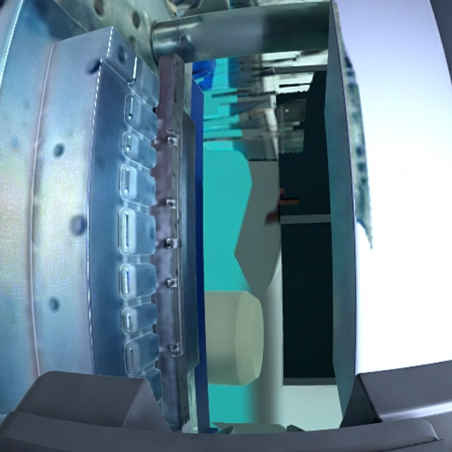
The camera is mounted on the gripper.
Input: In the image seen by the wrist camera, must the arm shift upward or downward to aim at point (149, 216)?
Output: Up.
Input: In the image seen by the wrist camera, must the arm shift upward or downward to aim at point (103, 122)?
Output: Up.
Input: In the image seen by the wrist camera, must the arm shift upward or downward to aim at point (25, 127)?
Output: Up.
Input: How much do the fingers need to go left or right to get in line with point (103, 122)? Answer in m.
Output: Left by 0.064 m.
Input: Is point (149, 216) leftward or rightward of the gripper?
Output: Left.
